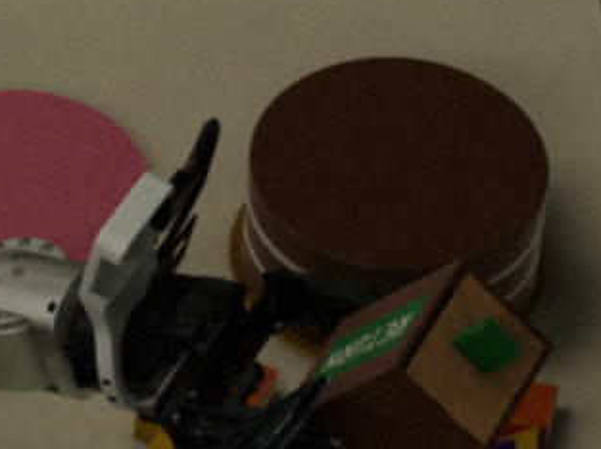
Looking at this photo, what's the depth of the box @ (473, 352)? 7.9 feet
Please give distance of the surface at (185, 64) from the box @ (473, 352). 1.5 feet
What's the 3D distance the surface at (321, 215) to the surface at (129, 175)? 0.4 feet
The surface at (479, 93) is how far from the surface at (200, 317)? 1.0 feet
